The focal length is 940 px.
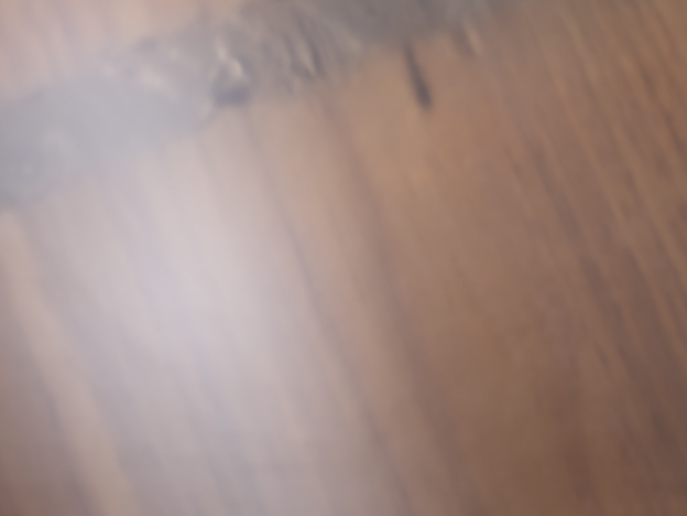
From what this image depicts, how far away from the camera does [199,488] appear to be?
17.4cm

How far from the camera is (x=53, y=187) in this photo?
0.578 feet

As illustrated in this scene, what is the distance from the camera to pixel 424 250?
0.177 metres

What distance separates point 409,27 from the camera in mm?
179

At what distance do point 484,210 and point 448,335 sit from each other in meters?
0.025

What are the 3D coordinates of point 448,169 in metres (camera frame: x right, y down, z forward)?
(0.020, -0.017, 0.178)

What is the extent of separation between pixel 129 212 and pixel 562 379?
8.7 centimetres

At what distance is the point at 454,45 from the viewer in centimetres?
17.9

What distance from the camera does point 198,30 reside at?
178 mm

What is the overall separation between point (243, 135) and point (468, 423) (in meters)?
0.068

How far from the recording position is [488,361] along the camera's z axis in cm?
17.6

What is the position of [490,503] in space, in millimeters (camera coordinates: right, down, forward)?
(27, 45, 175)

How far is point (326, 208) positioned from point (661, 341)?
0.222 feet

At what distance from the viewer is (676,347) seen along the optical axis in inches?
6.95

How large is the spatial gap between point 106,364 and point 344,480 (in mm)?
49

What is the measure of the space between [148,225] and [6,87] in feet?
0.121

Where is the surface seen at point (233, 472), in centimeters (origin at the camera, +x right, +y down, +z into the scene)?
(-2.0, 3.9, 17.4)

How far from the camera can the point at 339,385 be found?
17.5cm
